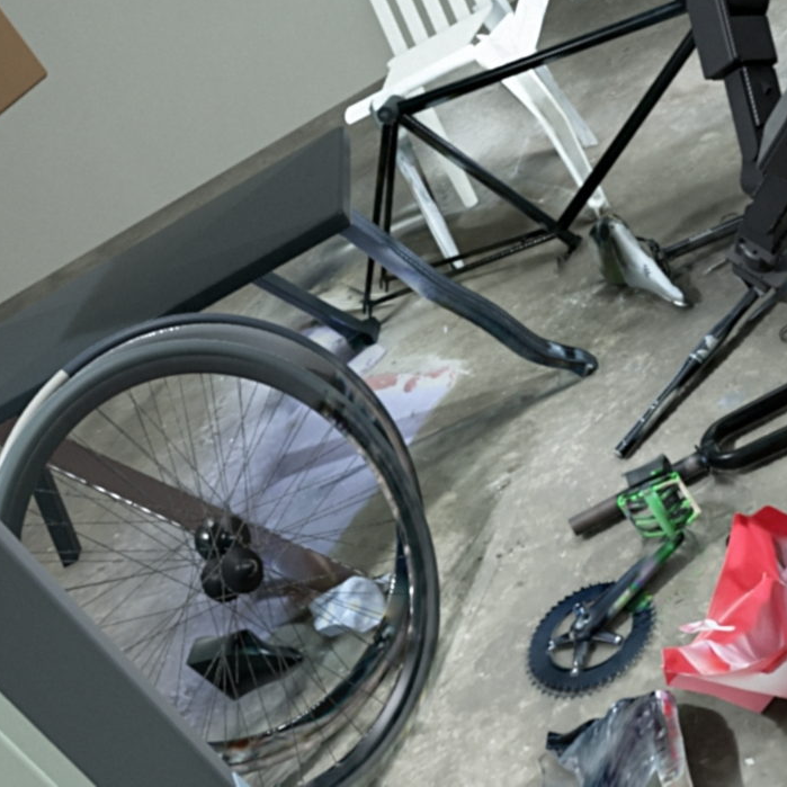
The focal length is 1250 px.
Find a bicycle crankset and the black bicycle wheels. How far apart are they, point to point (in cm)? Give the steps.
Bicycle crankset: pixel (592, 622), depth ≈ 168.4 cm
Black bicycle wheels: pixel (301, 385), depth ≈ 183.6 cm
Difference in the image plane ≈ 51.6 cm
Depth difference = 183.6 - 168.4 = 15.2 cm
Distance = sqrt(difference in the image plane^2 + depth difference^2) = sqrt(51.6^2 + 15.2^2) = 53.8 cm
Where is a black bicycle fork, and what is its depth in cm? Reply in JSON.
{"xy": [714, 435], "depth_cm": 185.3}
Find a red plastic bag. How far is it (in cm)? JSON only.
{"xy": [767, 618], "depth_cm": 137.2}
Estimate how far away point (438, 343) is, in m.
2.640
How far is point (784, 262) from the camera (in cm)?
199.2
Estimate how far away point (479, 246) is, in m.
2.928
